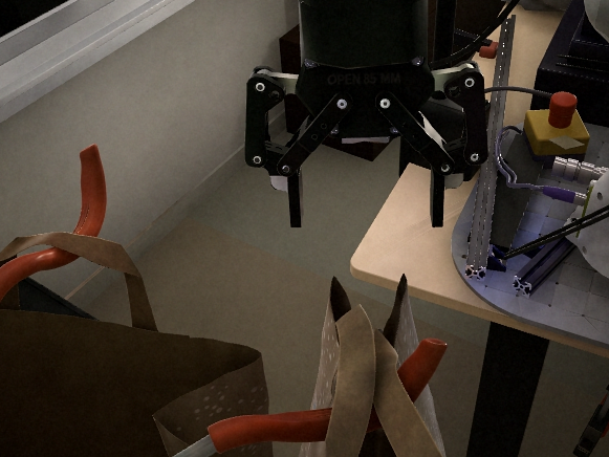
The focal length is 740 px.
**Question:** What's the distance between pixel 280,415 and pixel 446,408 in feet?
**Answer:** Measured point to point, pixel 280,415 and pixel 446,408 are 5.8 ft apart.

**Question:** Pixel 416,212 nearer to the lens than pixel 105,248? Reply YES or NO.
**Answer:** NO

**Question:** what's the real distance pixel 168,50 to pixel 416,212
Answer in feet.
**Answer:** Measured point to point, pixel 168,50 and pixel 416,212 are 4.8 ft apart.

